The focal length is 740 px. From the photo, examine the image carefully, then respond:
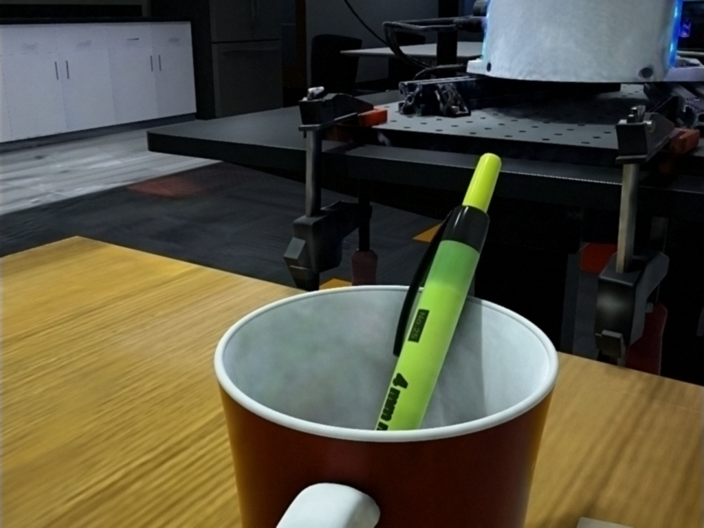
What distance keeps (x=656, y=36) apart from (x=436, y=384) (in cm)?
39.5

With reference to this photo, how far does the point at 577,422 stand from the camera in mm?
338

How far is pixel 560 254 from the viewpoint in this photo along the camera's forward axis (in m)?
0.51

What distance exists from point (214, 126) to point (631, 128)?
366 millimetres

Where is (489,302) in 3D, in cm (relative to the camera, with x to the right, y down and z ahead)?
(4.2, 1.2, 22.9)

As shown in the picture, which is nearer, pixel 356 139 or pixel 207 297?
pixel 207 297

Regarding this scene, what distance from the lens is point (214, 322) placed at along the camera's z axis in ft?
1.48

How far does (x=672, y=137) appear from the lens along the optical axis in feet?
1.37

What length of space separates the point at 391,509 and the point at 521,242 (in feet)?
1.21

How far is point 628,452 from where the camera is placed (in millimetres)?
314

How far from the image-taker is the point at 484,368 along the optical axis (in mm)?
230

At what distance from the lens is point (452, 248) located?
0.745 ft

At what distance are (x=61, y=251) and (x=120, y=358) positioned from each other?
0.22 metres

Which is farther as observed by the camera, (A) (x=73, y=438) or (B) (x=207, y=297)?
(B) (x=207, y=297)

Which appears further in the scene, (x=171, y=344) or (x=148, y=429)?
(x=171, y=344)

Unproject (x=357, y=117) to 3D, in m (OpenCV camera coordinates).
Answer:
(0.004, -0.105, 0.527)

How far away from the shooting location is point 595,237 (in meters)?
0.49
